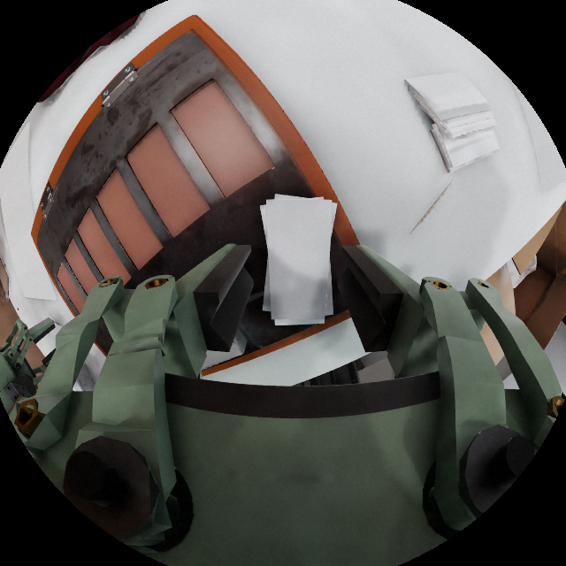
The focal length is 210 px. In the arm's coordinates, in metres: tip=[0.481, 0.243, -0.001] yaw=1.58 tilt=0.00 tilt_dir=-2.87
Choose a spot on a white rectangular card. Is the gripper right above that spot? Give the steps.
White rectangular card: at (294, 269)
Where the gripper would land: (295, 255)
Gap right in the image ≈ 0.000 m
Gap up in the image ≈ -0.009 m
Image right, in the arm's axes = (cos(yaw), sin(yaw)) = (cos(1.58), sin(1.58)) = (-0.009, 1.000)
Image up, in the arm's axes = (-sin(yaw), cos(yaw)) = (-1.000, -0.009)
Move = gap right · image right + gap up · image up = 0.000 · (-0.009, 1.000) + (-0.009) · (-1.000, -0.009) = (0.009, 0.000) m
New position = tip + move = (0.481, 0.243) + (0.009, 0.000) = (0.490, 0.243) m
Length of the move = √(0.009² + 0.000²) = 0.009 m
Lined up (within 0.02 m)? 0.009 < 0.02, so yes
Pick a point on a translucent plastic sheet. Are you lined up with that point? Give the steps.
Translucent plastic sheet: at (45, 290)
Where the gripper would land: (295, 255)
Gap right in the image ≈ -0.372 m
Gap up in the image ≈ -0.043 m
Image right, in the arm's axes = (cos(yaw), sin(yaw)) = (cos(1.58), sin(1.58)) = (-0.009, 1.000)
Image up, in the arm's axes = (-sin(yaw), cos(yaw)) = (-1.000, -0.009)
Move = gap right · image right + gap up · image up = -0.372 · (-0.009, 1.000) + (-0.043) · (-1.000, -0.009) = (0.046, -0.372) m
New position = tip + move = (0.481, 0.243) + (0.046, -0.372) = (0.527, -0.129) m
Length of the move = √(0.046² + (-0.372)²) = 0.375 m
Lined up (within 0.02 m)? 0.375 ≥ 0.02, so no
